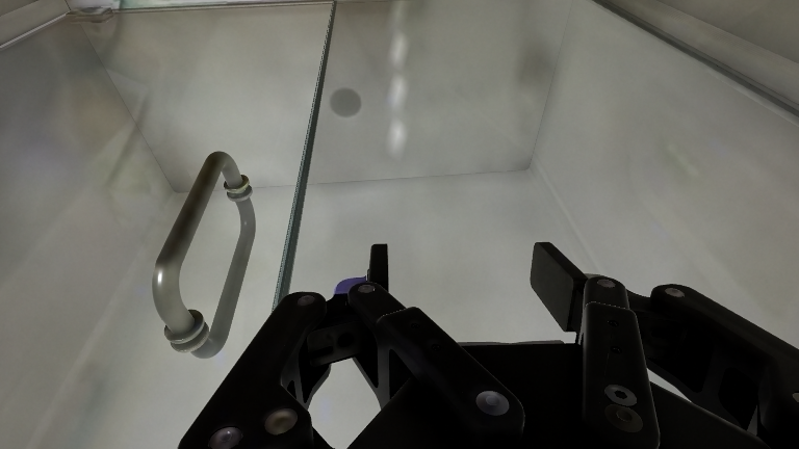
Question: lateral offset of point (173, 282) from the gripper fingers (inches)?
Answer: Left 8.0 in.

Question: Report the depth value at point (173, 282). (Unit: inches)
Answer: Approximately 11.8 in.

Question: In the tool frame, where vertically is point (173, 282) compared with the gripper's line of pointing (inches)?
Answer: Down 2.8 in.

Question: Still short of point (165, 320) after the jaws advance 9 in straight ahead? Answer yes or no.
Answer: No.

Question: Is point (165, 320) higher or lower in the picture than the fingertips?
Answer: Lower.

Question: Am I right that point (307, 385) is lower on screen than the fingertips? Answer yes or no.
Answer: Yes.

